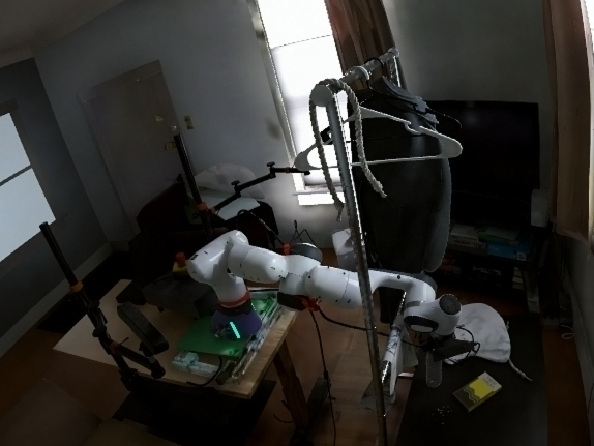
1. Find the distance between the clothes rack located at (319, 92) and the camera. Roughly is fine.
Approximately 0.7 meters
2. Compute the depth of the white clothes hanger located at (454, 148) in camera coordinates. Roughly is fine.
Approximately 0.9 meters
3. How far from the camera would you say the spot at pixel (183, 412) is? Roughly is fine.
Approximately 1.9 meters
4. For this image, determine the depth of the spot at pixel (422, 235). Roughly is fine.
Approximately 1.3 meters
